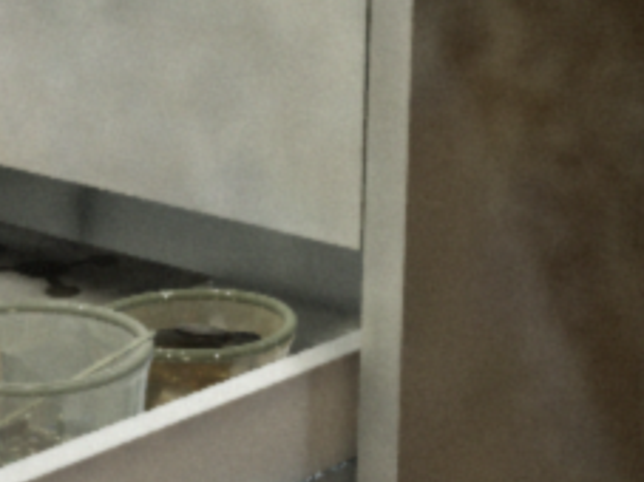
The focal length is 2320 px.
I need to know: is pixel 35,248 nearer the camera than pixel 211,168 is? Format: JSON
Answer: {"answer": false}
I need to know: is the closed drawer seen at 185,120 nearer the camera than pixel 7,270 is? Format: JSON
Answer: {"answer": true}
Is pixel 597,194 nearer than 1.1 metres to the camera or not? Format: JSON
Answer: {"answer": true}
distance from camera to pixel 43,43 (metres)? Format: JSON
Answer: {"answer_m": 0.830}
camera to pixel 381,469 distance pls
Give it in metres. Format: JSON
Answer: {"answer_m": 0.767}
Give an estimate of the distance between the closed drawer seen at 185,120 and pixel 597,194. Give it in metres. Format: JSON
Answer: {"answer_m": 0.152}
